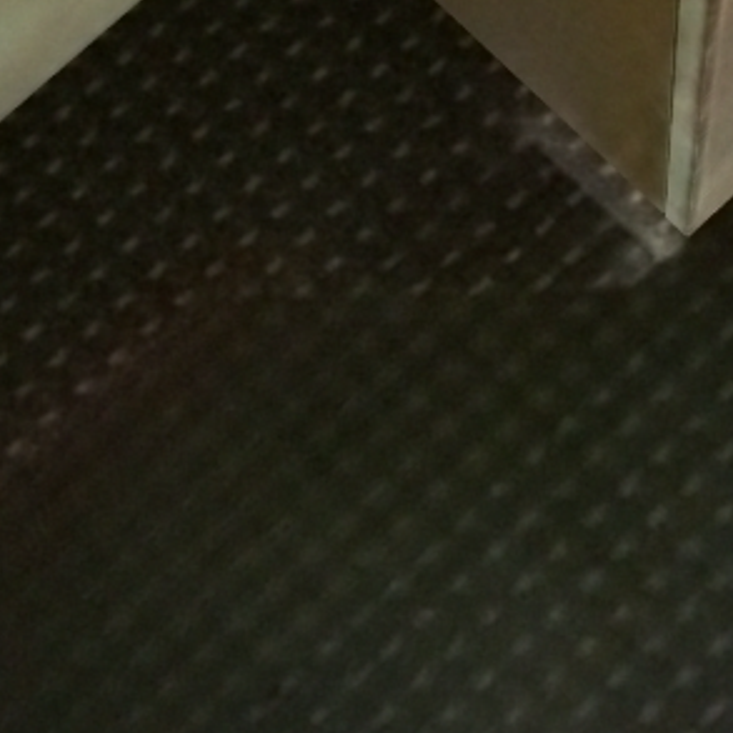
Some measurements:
In this photo, of pixel x=479, y=46 and pixel x=664, y=616, the more distant one is pixel x=479, y=46.
As the crow flies, pixel x=709, y=484 to pixel x=176, y=394 is 32.4 centimetres.
The distance from the camera to pixel x=514, y=23 is 78.2 centimetres.
Pixel x=539, y=726 sits 78.7 centimetres from the camera.
